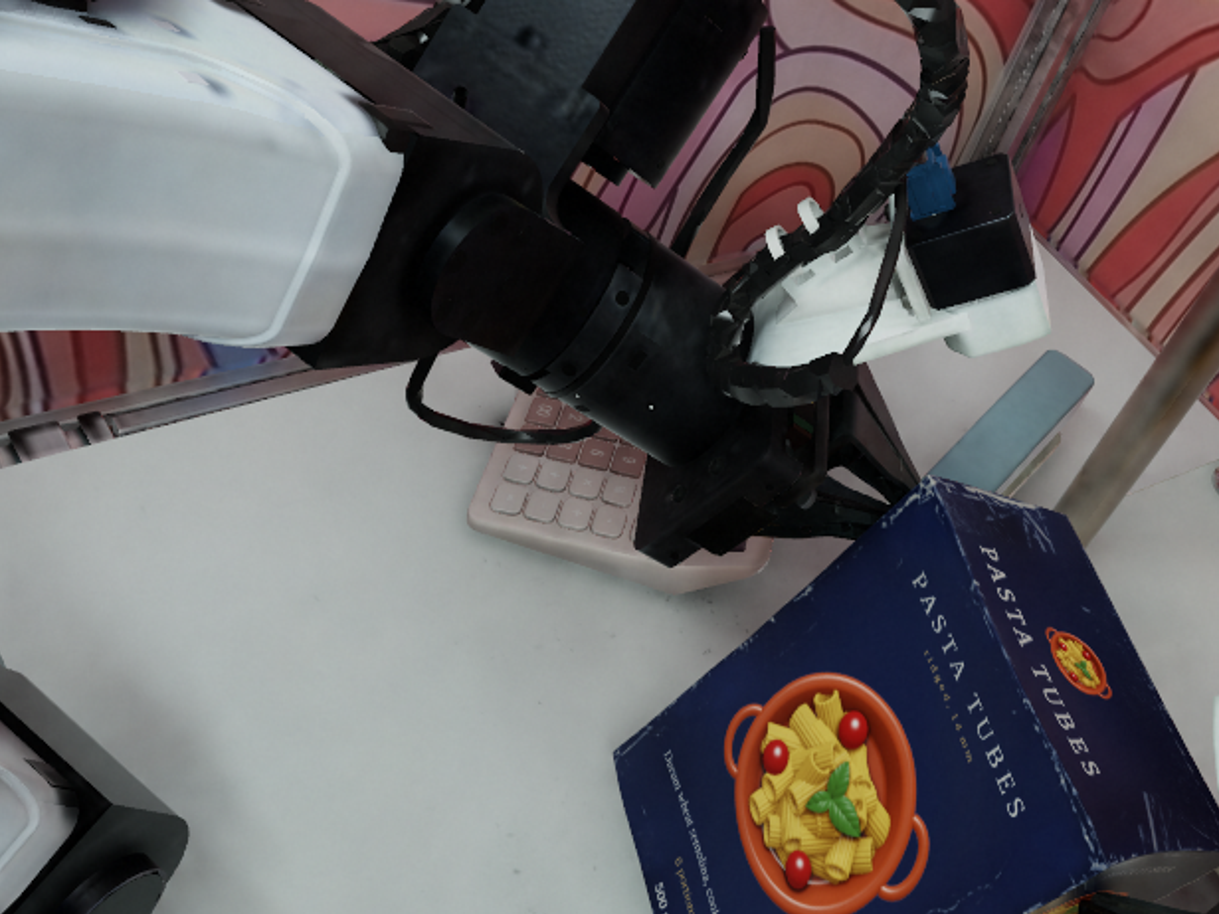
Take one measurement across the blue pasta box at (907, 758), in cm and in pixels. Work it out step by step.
Real size: about 20.6 cm
Endpoints: (647, 896), (1131, 641)
Size in pixels = sqrt((1131 - 647)^2 + (896 - 641)^2) = 547 px
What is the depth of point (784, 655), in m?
0.485
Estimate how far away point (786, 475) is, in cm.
38.5
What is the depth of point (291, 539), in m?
0.607
